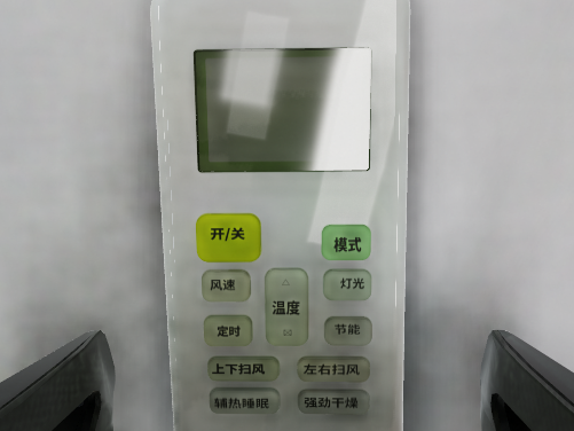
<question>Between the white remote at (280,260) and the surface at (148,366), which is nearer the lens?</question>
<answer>Looks like the white remote at (280,260).</answer>
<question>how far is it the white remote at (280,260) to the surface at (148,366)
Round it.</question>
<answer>approx 2 in</answer>
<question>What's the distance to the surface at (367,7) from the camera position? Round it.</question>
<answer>About 4 in from the camera.</answer>
